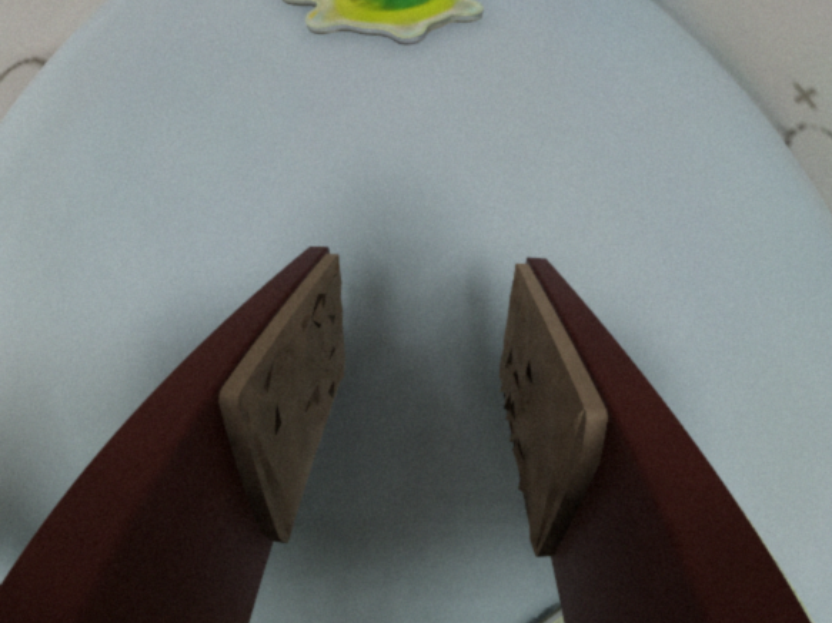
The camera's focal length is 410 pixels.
1. lateral delta fingertips to the point at (368, 0)
Reply in plain English.
That's 2.3 cm left.
2. lateral delta fingertips to the point at (323, 20)
Reply in plain English.
That's 3.9 cm left.
3. lateral delta fingertips to the point at (453, 13)
Reply in plain English.
That's 0.7 cm right.
4. What is the depth gap between the gripper fingertips and the point at (453, 13), along the approach direction only? Reply in plain English.
8.8 cm from the fingertips.
5. find the forward offset of the point at (323, 20) from the fingertips along the approach axis
Reply in plain English.
Roughly 8.7 cm.
